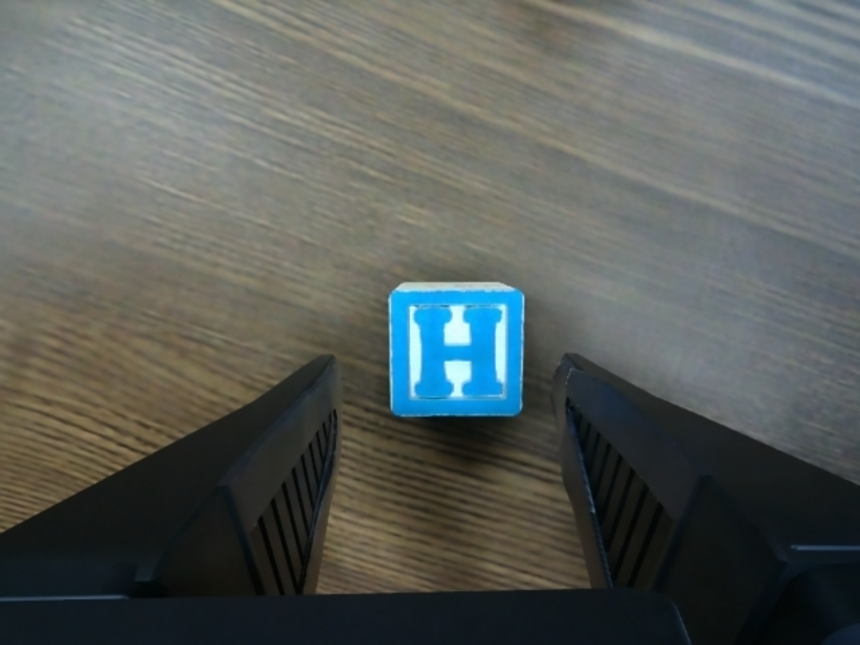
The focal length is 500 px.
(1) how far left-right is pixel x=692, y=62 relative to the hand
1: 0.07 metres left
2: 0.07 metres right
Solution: 2
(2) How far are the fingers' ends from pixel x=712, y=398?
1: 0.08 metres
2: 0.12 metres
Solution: 1
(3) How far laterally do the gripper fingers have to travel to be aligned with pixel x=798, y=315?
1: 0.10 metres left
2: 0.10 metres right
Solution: 2
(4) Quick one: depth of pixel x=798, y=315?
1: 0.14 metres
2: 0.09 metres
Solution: 1
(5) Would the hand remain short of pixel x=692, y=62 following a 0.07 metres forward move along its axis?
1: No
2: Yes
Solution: 1
